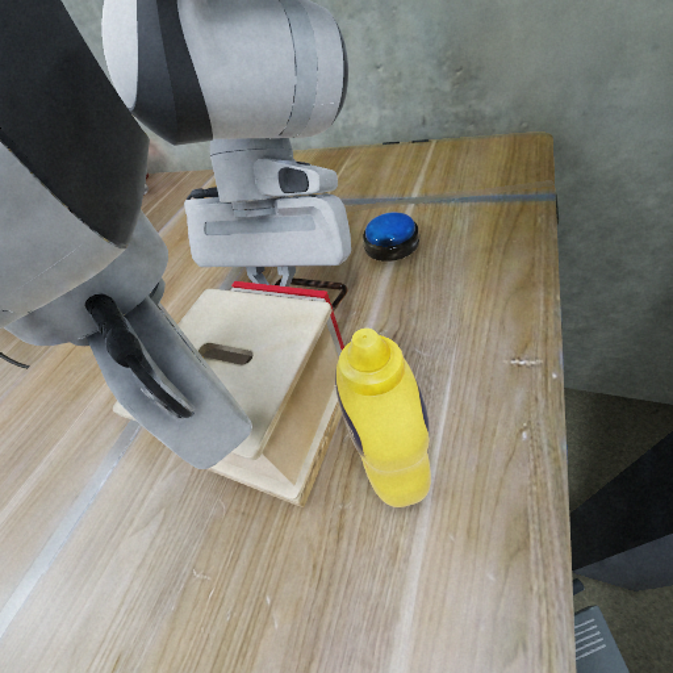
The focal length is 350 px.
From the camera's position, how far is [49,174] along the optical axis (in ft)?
0.205

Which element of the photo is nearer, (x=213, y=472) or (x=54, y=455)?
(x=213, y=472)

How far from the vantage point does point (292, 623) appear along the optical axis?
0.934 feet

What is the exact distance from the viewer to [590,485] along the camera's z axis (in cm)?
104.4

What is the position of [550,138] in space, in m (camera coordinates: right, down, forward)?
(0.395, -0.365, 0.652)

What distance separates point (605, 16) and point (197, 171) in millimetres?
934

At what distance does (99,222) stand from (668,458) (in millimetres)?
793

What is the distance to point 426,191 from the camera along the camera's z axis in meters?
0.630

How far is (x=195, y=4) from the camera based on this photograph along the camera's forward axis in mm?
203

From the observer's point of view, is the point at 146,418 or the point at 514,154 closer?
the point at 146,418

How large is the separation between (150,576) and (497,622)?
30.0 centimetres

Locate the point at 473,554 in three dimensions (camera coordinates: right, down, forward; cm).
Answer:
(11.2, 17.8, 28.8)

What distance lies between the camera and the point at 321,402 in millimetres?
354

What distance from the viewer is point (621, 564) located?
0.740m

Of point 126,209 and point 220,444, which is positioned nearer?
point 126,209

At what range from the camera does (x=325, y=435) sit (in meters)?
0.360

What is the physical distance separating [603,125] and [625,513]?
2.394 feet
